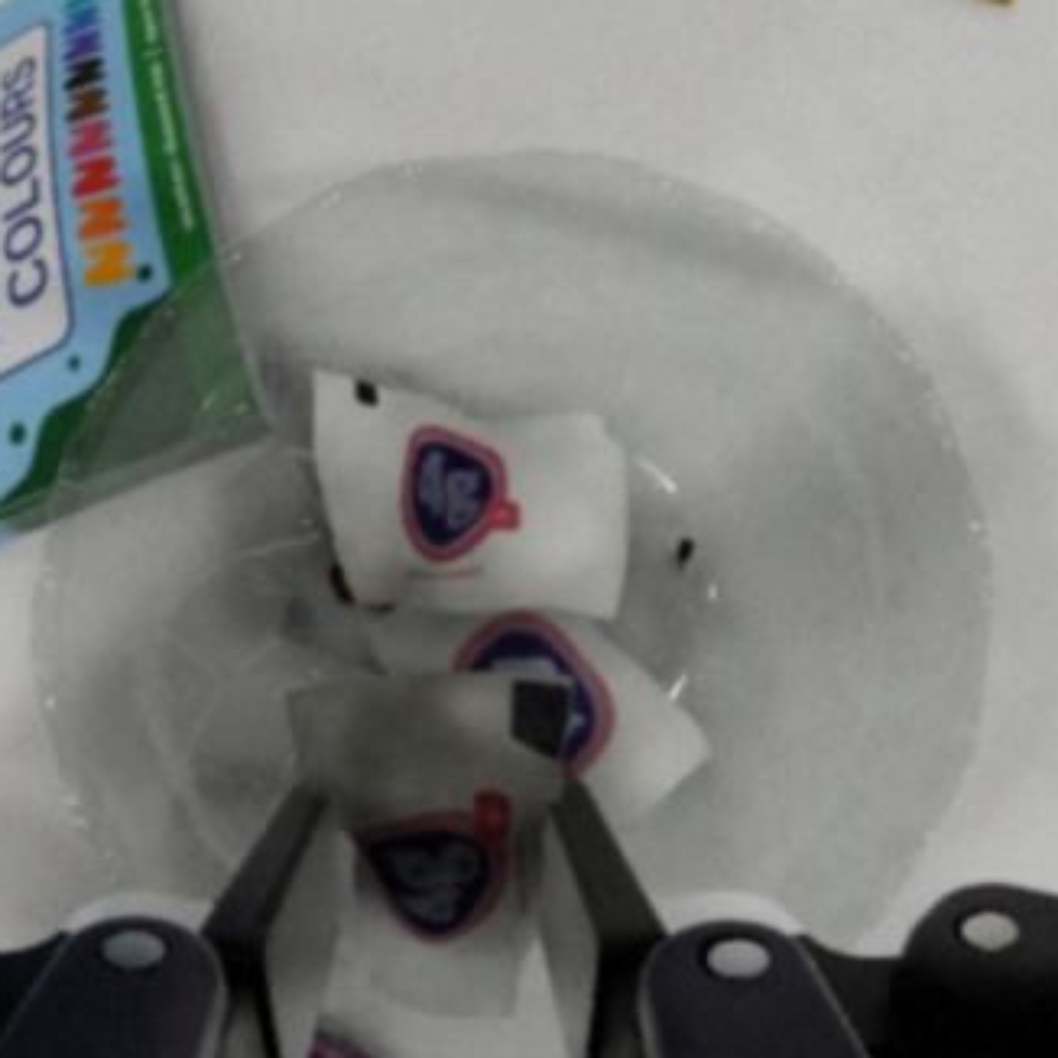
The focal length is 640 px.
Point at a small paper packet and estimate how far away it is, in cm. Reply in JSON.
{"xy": [475, 485], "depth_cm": 10.4}
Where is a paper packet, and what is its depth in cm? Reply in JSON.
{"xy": [433, 806], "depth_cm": 6.3}
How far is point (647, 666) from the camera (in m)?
0.103
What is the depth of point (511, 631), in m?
0.098
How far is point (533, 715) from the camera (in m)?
0.071
